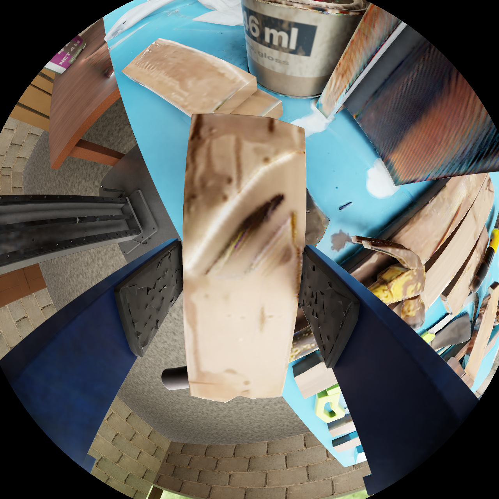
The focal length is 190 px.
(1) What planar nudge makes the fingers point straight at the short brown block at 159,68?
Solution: 0.088 m to the left / 0.180 m up
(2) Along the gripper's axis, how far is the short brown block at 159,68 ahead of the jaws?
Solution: 0.079 m
